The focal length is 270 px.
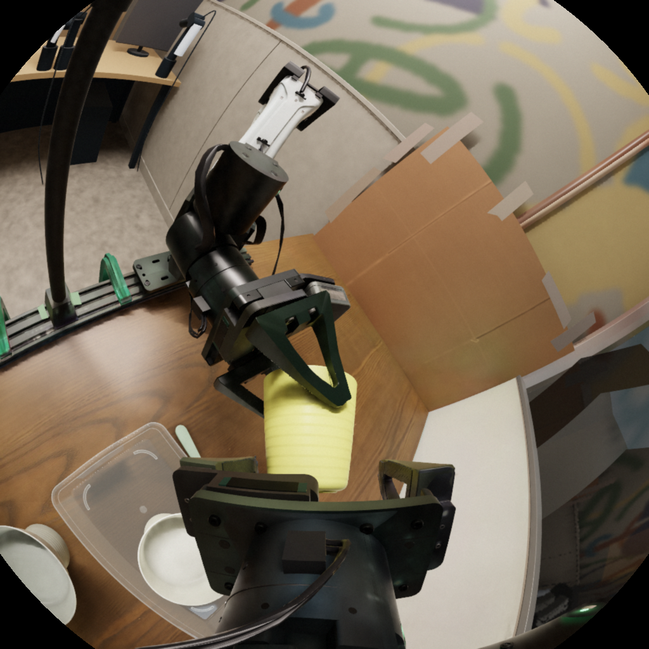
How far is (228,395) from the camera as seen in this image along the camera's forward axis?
8.97 inches

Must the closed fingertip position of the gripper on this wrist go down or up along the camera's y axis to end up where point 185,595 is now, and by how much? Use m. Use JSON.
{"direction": "down", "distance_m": 0.199}

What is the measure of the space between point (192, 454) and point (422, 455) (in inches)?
26.63

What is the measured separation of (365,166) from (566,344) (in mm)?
874

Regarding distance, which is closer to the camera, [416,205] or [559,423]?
[559,423]

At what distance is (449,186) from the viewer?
667 mm

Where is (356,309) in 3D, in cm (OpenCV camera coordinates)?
(10.9, -5.1, 92.5)

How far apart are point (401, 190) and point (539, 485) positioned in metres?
0.860

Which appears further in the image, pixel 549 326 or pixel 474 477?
pixel 549 326

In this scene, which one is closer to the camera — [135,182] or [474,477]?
[474,477]

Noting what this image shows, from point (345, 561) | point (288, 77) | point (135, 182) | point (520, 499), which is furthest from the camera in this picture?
point (135, 182)

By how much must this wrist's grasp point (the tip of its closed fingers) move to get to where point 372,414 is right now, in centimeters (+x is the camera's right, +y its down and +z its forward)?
(14.1, 14.7, 54.9)

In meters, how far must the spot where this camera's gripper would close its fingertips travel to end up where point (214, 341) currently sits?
0.123

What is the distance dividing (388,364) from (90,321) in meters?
0.846

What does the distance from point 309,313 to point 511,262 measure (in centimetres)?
75.0

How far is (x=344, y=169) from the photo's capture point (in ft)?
2.680

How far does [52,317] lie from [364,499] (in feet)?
2.383

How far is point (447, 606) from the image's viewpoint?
0.257 m

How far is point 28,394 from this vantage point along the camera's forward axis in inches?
8.55

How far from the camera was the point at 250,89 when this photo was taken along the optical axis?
0.833 meters

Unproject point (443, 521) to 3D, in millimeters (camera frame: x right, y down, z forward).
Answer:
(60, 100, 105)

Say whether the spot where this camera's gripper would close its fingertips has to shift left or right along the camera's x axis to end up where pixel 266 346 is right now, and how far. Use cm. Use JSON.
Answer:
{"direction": "left", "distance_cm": 3.0}

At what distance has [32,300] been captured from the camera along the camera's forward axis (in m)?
0.686

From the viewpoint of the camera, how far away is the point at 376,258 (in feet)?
2.824

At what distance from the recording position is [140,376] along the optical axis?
37.0 centimetres

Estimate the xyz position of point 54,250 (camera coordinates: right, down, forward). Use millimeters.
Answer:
(-308, -85, 196)

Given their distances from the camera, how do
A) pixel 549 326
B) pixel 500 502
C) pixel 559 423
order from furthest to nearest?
pixel 549 326 > pixel 559 423 > pixel 500 502
